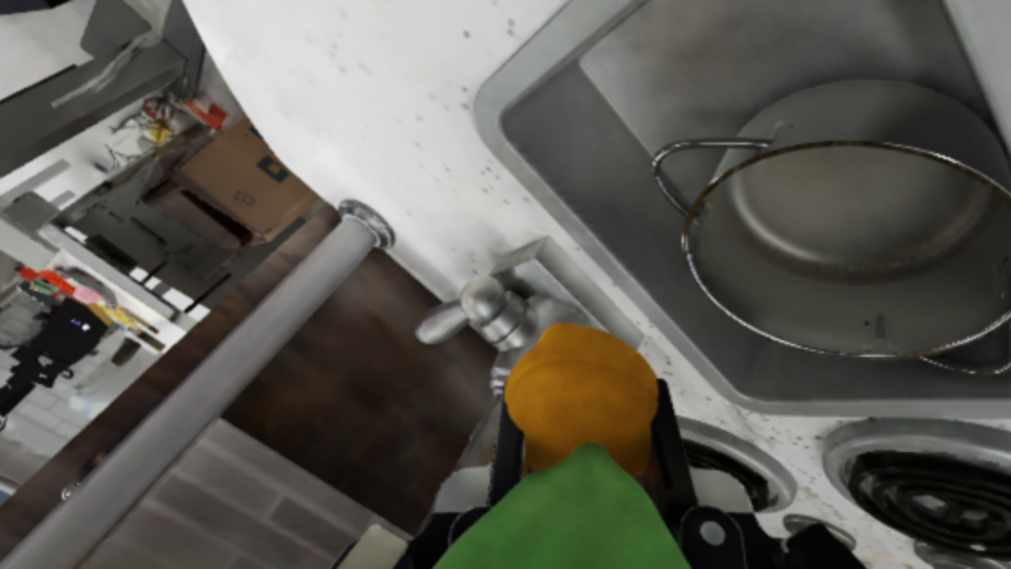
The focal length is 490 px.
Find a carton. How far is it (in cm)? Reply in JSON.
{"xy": [245, 189], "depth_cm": 124.1}
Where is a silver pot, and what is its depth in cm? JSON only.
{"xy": [880, 244], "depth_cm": 26.1}
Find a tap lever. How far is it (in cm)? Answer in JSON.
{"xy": [490, 304], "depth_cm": 25.9}
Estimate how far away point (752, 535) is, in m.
0.101
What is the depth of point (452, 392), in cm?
38.6
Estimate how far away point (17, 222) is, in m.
0.874
